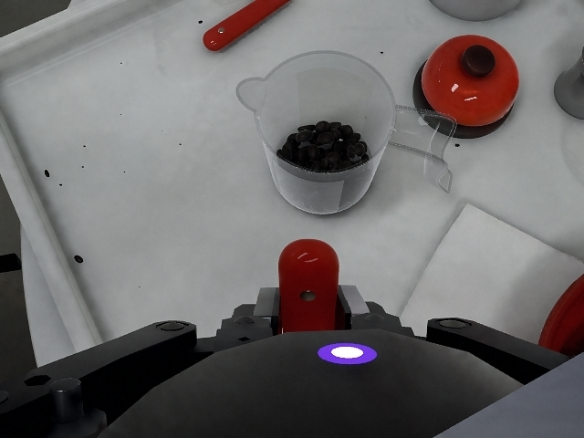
deeper of the red handled knife located at (246, 14) and the clear cup located at (325, 91) = The red handled knife.
estimated depth of the point at (574, 330) = 38.5 centimetres.
the red handled knife located at (246, 14) / the clear cup located at (325, 91) distance = 11.2 centimetres.
the point at (486, 96) observed depth = 42.0 centimetres.
larger camera distance the point at (257, 164) or the point at (285, 282) = The point at (257, 164).
the point at (140, 115) distance to camera = 46.2 centimetres.
the point at (69, 151) z distance from camera = 45.3 centimetres.
the point at (401, 212) depth value = 43.1 centimetres.
